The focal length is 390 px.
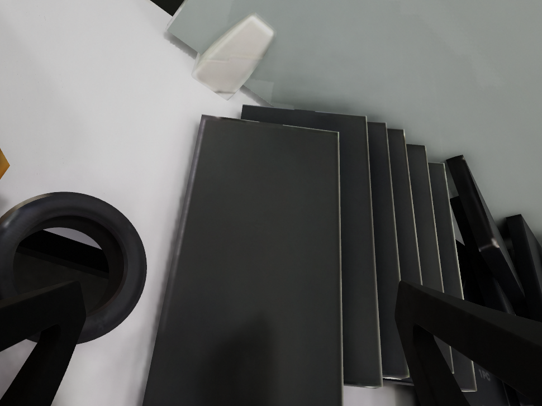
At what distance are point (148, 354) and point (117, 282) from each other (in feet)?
0.132

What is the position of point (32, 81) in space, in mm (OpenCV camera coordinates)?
(-125, -63, 203)

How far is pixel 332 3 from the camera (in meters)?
0.238

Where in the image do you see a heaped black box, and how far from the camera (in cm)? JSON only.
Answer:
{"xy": [498, 268], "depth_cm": 32.0}

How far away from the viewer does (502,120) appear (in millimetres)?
304

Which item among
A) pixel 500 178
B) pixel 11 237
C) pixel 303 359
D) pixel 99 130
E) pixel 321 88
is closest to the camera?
pixel 11 237

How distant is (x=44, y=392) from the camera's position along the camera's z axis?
10.2 cm

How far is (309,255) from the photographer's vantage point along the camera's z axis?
0.720 ft

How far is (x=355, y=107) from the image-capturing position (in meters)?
0.309

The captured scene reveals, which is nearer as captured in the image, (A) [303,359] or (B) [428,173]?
(A) [303,359]

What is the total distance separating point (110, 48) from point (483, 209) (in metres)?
0.294

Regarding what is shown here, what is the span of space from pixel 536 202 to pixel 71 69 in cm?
42.2

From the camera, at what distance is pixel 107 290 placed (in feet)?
0.690

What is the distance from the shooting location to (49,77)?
209 mm

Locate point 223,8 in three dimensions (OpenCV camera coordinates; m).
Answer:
(-0.030, -0.124, 0.249)

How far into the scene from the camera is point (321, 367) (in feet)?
0.630

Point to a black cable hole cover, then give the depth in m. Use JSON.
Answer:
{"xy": [123, 288], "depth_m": 0.197}

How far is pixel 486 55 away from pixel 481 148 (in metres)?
0.099

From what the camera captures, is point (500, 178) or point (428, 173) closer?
point (428, 173)
